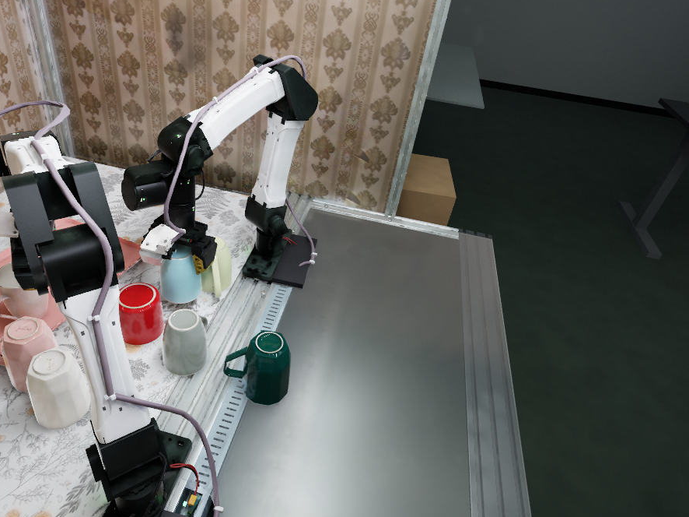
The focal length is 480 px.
est. length of the white mug at (55, 371) ... 13 cm
the gray mug at (177, 360) physical width ... 8 cm
the gray mug at (177, 360) end-to-end length ... 12 cm
distance from the white mug at (55, 371) to the gray mug at (177, 360) ... 20 cm
the gray mug at (177, 360) depth from viewpoint ... 83 cm
